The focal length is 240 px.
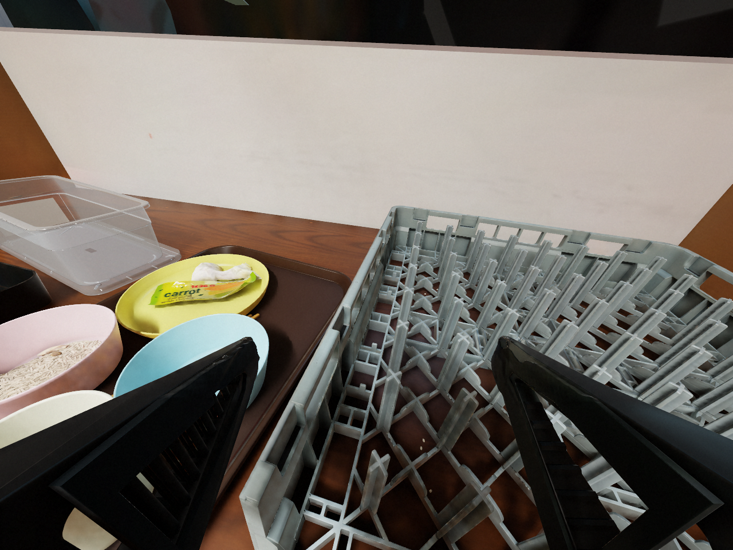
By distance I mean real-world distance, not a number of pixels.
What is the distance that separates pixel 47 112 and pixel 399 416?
3.613 feet

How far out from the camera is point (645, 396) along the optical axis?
0.813 feet

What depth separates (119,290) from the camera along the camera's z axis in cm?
36.5

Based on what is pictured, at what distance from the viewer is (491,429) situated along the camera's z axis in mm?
234

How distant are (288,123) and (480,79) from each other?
39.3 cm

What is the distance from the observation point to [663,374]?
23.6 centimetres

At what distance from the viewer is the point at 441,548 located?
167 mm

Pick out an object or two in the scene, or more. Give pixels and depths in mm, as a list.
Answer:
- crumpled white tissue [208, 271]: 374 mm
- clear plastic bin [52, 218]: 489 mm
- rice [29, 377]: 230 mm
- grey dishwasher rack [686, 323]: 365 mm

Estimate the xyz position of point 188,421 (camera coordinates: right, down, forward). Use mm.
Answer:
(-46, 37, 60)

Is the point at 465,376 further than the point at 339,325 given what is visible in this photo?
Yes

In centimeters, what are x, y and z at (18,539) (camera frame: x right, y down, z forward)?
(-4.9, 3.7, 3.3)

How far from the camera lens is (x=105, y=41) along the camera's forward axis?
0.505 metres

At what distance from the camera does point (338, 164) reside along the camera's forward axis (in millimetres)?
552

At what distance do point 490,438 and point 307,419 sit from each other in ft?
0.588

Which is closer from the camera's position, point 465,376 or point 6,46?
point 465,376

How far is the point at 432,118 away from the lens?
47.2 centimetres

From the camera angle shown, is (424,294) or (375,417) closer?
(375,417)

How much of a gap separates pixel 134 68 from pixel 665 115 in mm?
1051
